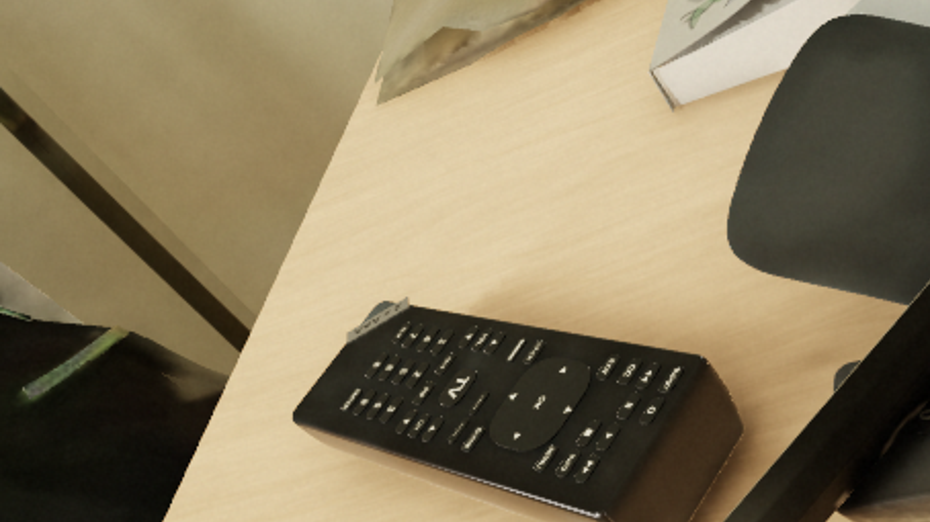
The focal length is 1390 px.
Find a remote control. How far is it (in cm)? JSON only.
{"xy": [627, 471], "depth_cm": 35.5}
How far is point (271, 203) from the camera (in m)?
1.496
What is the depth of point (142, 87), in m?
1.414
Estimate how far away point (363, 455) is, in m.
0.446
